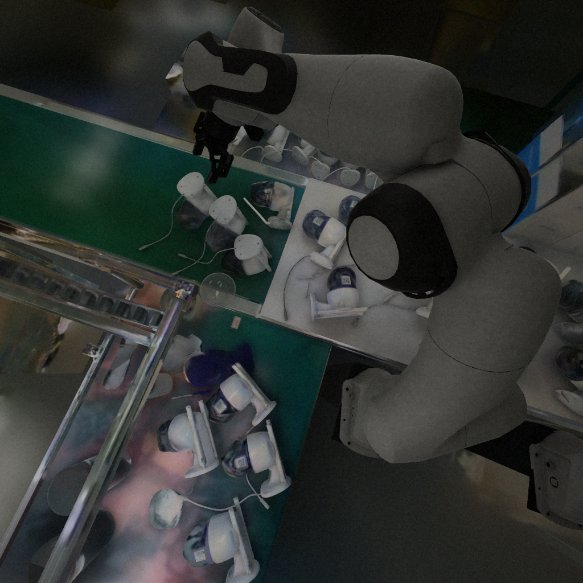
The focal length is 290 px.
Find the difference in distance from the camera, the spot at <62, 339> versus the grey flared strip near <126, 348>. Tell me briefly. By about 50.4 centimeters.
Which is nearer to the camera, would you say: the spot at <360, 386> or the spot at <522, 407>? Answer in a sentence. The spot at <522, 407> is nearer.
Out of the spot at <469, 442> and the spot at <4, 327>, which one is the farther away? Answer in a sentence. The spot at <4, 327> is more distant.
For this image, determine the depth of the spot at <4, 363>. Answer in a sentence. It's 108.3 centimeters away.
Is the spot at <63, 190> at less than 200 centimeters from the camera? (Y/N) Y
